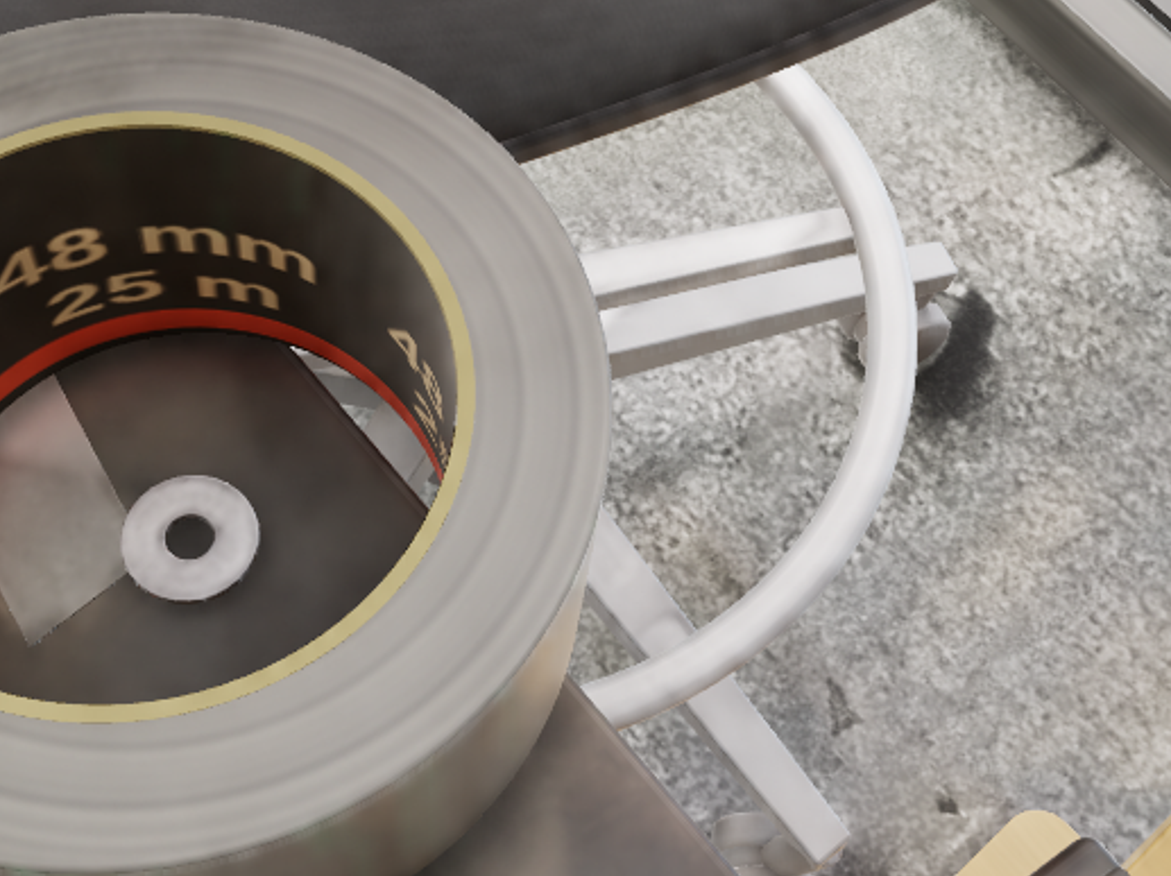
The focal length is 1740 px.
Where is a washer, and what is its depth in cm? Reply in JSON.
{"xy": [168, 508], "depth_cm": 24.9}
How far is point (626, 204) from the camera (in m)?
1.274
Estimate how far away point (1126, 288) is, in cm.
125.0
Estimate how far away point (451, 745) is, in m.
0.188
